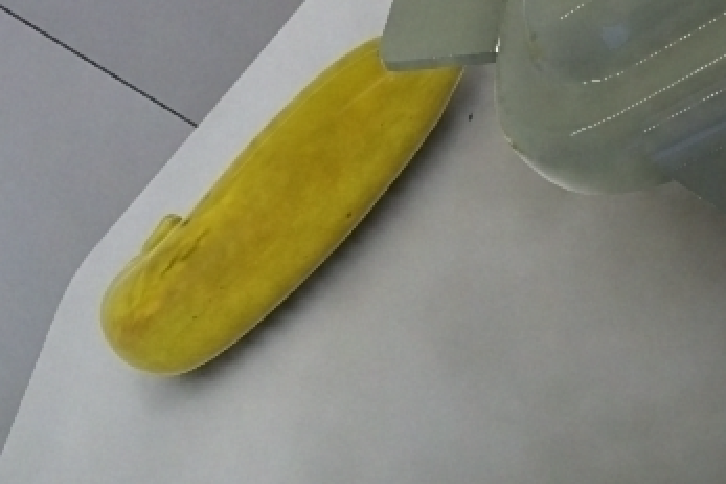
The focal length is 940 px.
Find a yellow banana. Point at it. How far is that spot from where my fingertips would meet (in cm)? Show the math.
Where the fingertips would meet: at (435, 465), depth: about 7.5 cm
Yellow banana: at (298, 151), depth: about 25.6 cm
Forward = object depth - fingertip depth = 25.6 - 7.5 = 18.1 cm
Right of the fingertips: about -1.8 cm
Down from the fingertips: about -1.6 cm
Total distance = sqrt(forward^2 + right^2 + down^2) = sqrt(18.1^2 + (-1.8)^2 + (-1.6)^2) = 18.3 cm
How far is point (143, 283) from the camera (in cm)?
29.6
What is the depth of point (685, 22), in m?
0.090
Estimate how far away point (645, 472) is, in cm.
14.2
